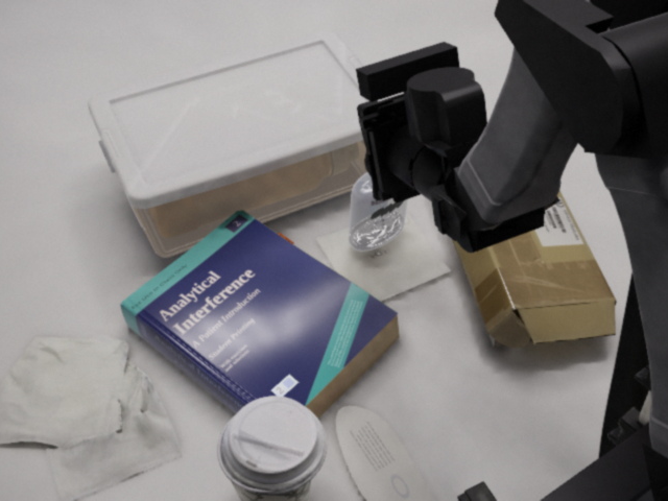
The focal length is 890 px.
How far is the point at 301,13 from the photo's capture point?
1394mm

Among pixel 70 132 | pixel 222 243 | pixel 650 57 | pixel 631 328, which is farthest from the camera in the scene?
pixel 631 328

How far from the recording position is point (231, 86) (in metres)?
1.088

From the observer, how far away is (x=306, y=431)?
75.9cm

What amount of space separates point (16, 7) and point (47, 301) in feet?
2.039

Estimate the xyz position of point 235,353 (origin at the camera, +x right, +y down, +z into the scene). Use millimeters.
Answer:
(-102, 107, 920)

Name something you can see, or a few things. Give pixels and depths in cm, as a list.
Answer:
- white napkin [62, 376]: 95.3 cm
- blue book [303, 325]: 94.0 cm

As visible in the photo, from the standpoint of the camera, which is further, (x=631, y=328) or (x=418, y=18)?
(x=631, y=328)

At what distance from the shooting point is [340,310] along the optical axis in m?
0.951

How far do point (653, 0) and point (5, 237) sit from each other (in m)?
0.847

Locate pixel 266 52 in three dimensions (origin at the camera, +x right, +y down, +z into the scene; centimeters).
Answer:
(-8.5, -25.0, 112.3)

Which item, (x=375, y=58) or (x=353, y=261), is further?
(x=375, y=58)

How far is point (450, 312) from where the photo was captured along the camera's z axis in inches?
39.39

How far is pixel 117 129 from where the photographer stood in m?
1.028

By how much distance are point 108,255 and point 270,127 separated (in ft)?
0.822

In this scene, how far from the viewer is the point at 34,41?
136.3cm

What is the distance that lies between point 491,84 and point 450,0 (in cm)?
21.6

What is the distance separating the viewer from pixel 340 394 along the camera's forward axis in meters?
0.928
